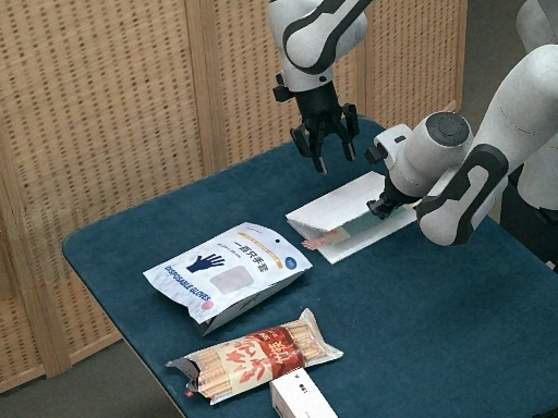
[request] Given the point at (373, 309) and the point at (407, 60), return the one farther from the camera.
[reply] the point at (407, 60)
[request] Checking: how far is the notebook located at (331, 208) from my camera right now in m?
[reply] 2.37m
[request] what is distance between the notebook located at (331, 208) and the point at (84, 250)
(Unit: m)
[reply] 0.47m
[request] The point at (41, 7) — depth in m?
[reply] 2.50m
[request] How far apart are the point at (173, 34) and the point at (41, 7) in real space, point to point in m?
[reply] 0.35m
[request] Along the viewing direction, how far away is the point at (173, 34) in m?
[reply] 2.76m
